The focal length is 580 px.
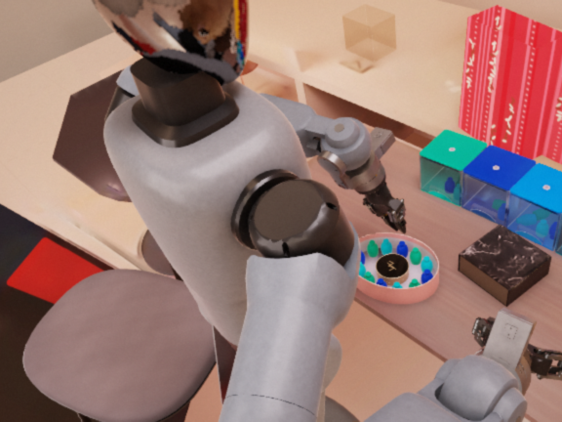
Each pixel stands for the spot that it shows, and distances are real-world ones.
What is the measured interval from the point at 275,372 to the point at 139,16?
36.8 centimetres

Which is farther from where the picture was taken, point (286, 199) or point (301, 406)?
point (286, 199)

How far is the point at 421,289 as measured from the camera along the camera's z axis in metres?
1.205

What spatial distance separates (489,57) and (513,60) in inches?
2.98

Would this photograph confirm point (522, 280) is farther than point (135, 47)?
Yes

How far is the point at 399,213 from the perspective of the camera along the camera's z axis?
1.220 m

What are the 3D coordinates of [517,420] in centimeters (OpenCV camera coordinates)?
(25.9, 22.9, 62.7)

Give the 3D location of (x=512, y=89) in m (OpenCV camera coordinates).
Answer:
(0.529, -0.278, 1.308)

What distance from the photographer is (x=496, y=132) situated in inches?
55.07

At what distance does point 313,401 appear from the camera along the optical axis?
0.518 meters

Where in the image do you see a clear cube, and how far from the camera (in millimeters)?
(377,34), 1792 millimeters

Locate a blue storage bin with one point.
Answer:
(498, 174)

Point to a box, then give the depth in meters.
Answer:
(496, 253), 1.214 meters

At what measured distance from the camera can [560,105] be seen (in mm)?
1254

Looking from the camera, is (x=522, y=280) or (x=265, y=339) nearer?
(x=265, y=339)

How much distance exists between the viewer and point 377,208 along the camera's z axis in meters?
1.221

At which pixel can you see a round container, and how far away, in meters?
(390, 270), 1.270 meters

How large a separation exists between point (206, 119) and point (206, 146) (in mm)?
37

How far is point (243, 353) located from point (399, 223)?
75.5 centimetres

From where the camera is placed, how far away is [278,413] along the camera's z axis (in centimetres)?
49.2

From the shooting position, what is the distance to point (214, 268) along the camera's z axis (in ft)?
2.370
